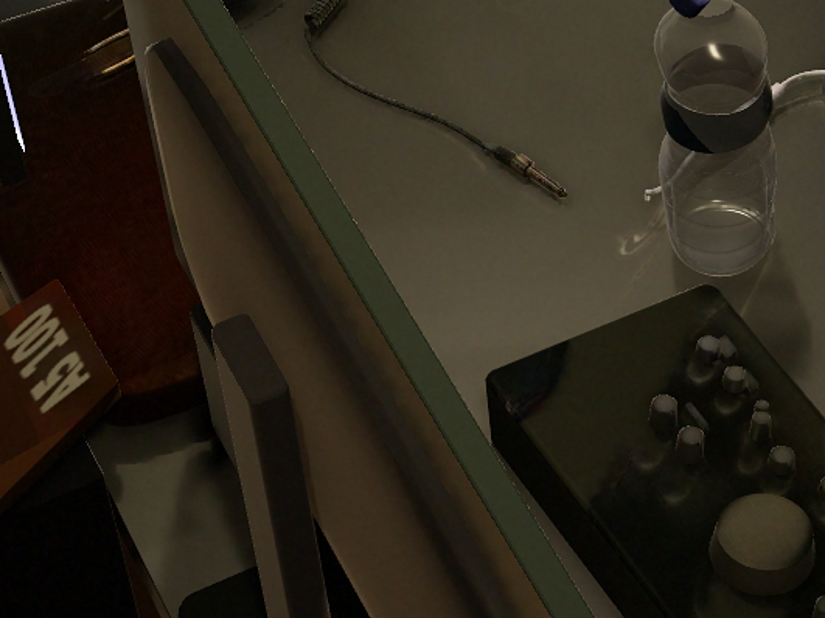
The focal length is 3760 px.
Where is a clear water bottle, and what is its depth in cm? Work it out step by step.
Location: (698, 163)
Edges: (663, 140), (771, 136)
Apparent size = √((771 − 663)² + (140 − 136)²) = 108 px
Real size ≈ 6.1 cm
Depth = focal length × real size / apparent size = 3760 × 6.1 / 108 = 212.4 cm
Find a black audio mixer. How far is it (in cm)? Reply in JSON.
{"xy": [687, 489], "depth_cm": 202.9}
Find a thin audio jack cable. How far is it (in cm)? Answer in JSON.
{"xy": [525, 168], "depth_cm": 223.3}
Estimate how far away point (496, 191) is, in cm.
223.6
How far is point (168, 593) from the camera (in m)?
2.07
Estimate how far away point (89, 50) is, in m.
2.25
